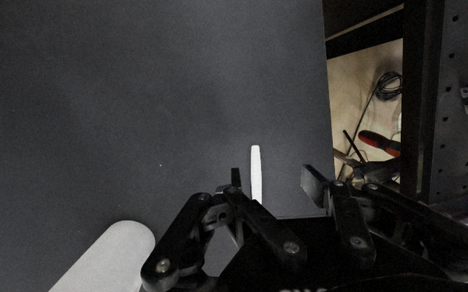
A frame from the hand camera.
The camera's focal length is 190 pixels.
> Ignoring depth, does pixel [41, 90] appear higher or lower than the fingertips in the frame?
higher
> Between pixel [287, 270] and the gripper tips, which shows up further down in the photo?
pixel [287, 270]
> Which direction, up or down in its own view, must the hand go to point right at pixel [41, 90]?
up
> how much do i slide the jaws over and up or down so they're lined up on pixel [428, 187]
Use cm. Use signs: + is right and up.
(+19.2, -3.2)
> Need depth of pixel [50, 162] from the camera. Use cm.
22.7
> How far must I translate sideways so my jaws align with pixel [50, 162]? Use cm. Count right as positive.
-25.4
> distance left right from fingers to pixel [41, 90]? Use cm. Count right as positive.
-23.8
